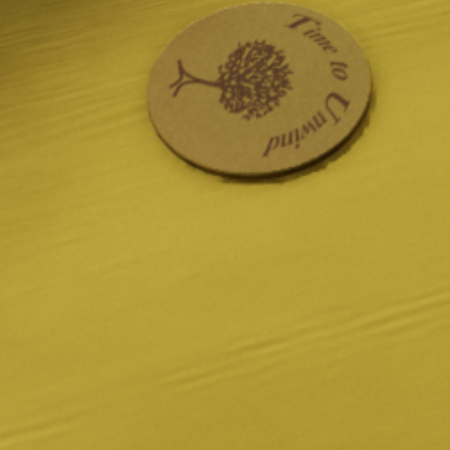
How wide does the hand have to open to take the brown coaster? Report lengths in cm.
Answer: about 9.7 centimeters
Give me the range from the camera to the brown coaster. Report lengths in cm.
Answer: about 38.3 centimeters
